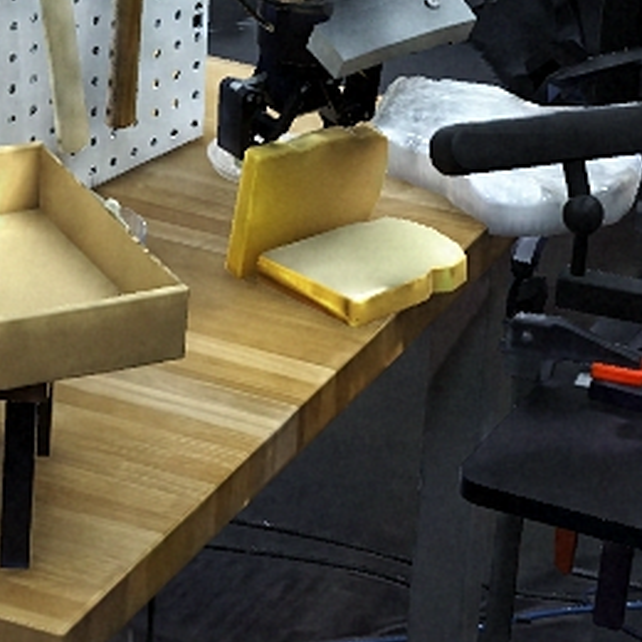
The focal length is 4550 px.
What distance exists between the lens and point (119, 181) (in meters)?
3.56

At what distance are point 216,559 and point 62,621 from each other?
1599 millimetres

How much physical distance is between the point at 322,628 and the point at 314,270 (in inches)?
43.24

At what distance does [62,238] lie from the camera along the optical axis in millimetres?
3103

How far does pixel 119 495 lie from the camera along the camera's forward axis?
3.10m

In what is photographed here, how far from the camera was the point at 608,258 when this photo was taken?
17.150ft

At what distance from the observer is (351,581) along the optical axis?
451.7cm

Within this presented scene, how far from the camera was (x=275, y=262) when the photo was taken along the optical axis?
339.4 centimetres

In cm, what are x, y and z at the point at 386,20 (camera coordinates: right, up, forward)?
(4.8, 21.9, 331.7)

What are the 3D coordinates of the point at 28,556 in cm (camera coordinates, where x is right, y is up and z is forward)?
(-19.2, -15.5, 299.5)

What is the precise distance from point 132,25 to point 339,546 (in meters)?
1.23

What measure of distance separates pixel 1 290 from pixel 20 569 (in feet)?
0.61

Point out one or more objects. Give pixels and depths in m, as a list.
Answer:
- hammer (75, 119): 3.380 m

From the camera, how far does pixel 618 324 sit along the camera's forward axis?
3.31 meters

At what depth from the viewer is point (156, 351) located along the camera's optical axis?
9.659 ft
